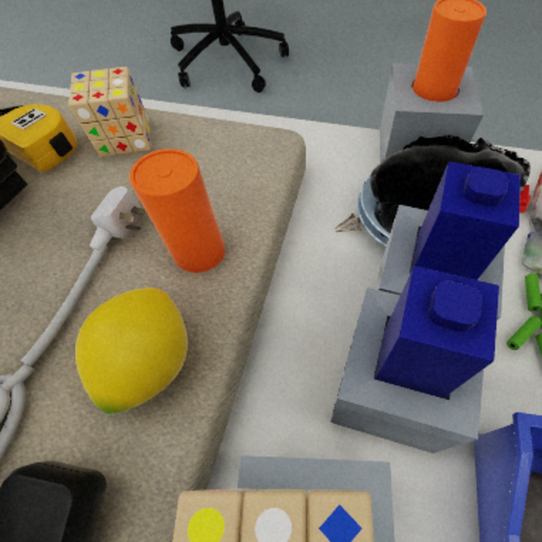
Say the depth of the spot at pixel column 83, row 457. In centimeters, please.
23.2

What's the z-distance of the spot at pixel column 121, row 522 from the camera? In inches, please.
8.0

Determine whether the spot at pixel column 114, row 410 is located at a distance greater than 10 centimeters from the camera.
Yes

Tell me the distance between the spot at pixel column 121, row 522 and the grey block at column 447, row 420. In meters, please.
0.223

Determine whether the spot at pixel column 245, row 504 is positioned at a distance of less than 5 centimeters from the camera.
No

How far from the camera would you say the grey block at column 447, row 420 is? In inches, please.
7.4

